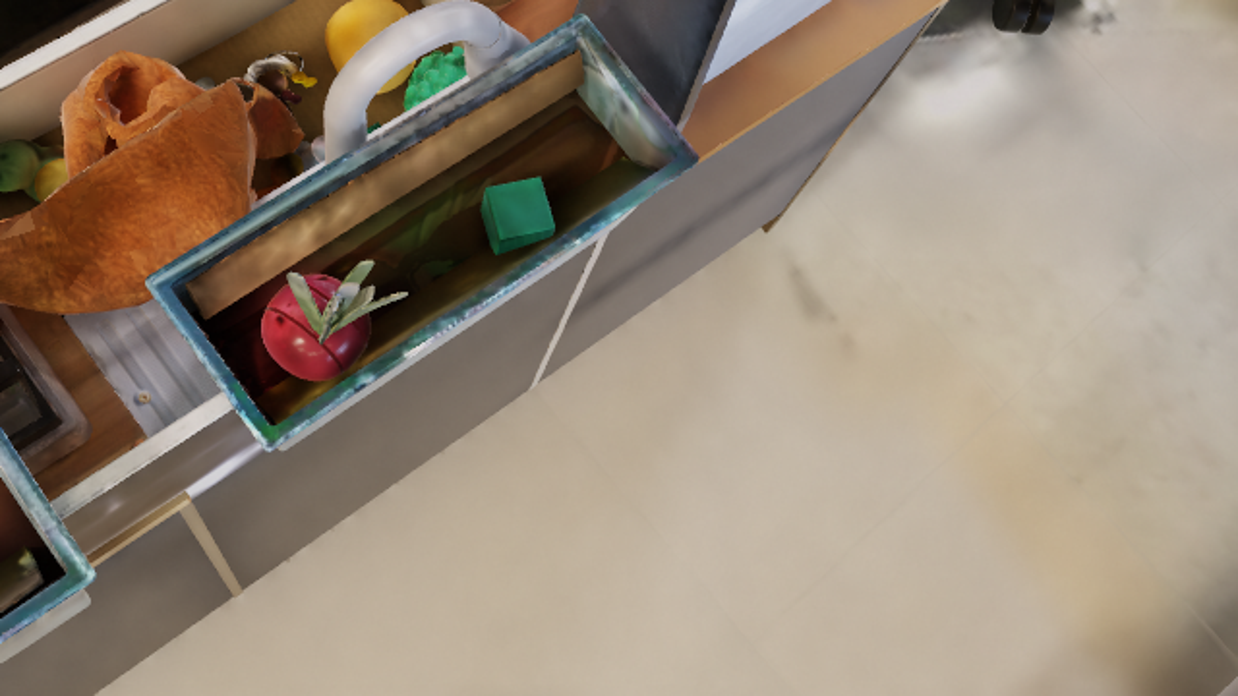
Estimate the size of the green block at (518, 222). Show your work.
Real size ~ 3.2 cm
Edge pixels: (507, 184), (525, 245)
Apparent size = sqrt((525 - 507)**2 + (245 - 184)**2) = 64 px
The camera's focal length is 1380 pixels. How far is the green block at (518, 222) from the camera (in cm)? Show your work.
Distance = focal length * real size / apparent size = 1380 * 3.2 / 64 = 69.0 cm
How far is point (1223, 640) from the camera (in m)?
1.487
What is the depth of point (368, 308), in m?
0.607
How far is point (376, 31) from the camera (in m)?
0.913
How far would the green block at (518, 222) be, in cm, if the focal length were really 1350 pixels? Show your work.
Distance = focal length * real size / apparent size = 1350 * 3.2 / 64 = 67.5 cm
